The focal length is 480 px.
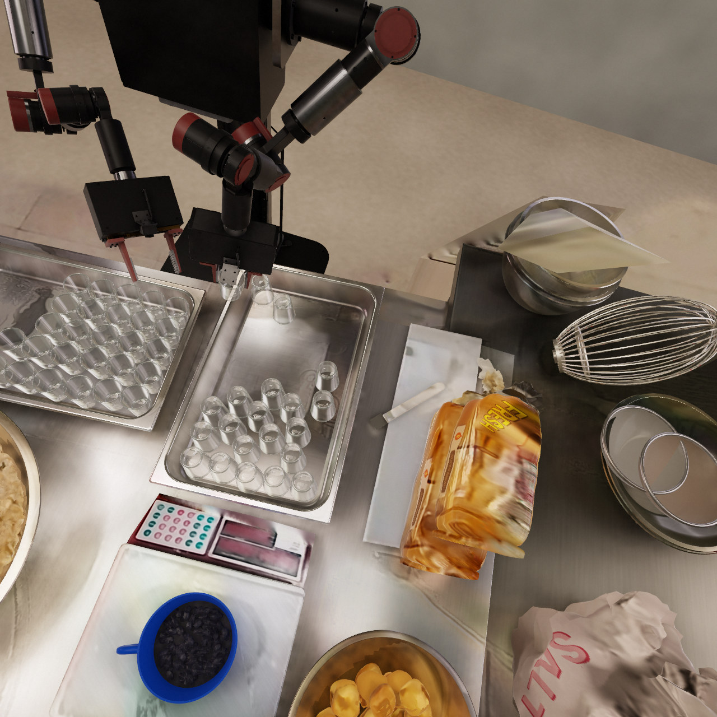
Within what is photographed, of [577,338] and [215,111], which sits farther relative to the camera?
[577,338]

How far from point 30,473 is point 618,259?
1.184 m

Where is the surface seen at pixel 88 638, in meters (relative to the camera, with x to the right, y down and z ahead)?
(-0.396, 0.412, 0.701)

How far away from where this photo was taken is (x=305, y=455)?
0.948 metres

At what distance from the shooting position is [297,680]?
0.798m

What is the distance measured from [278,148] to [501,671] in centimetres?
103.8

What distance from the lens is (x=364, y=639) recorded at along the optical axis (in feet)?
2.425

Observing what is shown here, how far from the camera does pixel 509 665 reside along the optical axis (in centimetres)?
85.8

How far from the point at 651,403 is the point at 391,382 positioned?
58.7 centimetres

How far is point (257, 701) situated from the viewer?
0.699 m

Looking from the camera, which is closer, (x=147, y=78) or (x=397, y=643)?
(x=397, y=643)

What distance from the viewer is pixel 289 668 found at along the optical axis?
2.638ft

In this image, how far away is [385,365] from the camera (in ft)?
3.594

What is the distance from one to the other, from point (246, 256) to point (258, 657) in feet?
2.076

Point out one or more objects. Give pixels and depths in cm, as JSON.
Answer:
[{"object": "bagged bread loaf", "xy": [483, 497], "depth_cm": 76.1}, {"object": "large wire whisk", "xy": [559, 357], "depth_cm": 108.9}, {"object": "blue plastic cup", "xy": [198, 651], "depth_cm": 68.8}]

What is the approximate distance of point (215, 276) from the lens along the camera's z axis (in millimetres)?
894

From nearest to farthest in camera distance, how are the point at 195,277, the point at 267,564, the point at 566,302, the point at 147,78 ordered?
the point at 267,564, the point at 147,78, the point at 566,302, the point at 195,277

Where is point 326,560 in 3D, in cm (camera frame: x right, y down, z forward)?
(-5.9, 37.7, 88.9)
